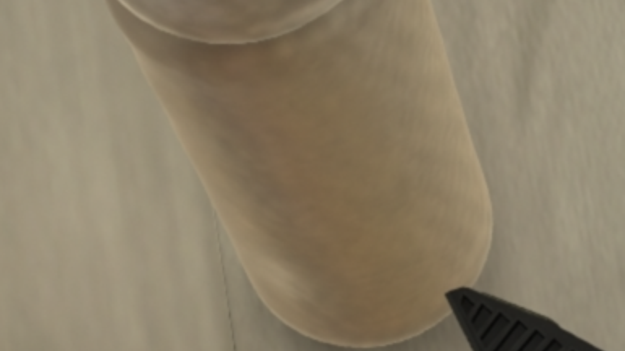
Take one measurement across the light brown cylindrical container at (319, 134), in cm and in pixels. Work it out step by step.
True size ≈ 6.2 cm
Edge pixels: (196, 170), (457, 95)
Size in pixels = √((457 − 196)² + (170 − 95)²) = 272 px
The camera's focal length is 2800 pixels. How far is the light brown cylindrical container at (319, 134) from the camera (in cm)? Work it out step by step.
Distance from the camera = focal length × true size ÷ size in pixels = 2800 × 6.2 ÷ 272 = 63.8 cm
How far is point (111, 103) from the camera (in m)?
0.776
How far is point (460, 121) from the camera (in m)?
0.648
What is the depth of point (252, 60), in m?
0.552
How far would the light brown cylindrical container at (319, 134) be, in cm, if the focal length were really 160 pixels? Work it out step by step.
Distance from the camera = focal length × true size ÷ size in pixels = 160 × 6.2 ÷ 272 = 3.6 cm
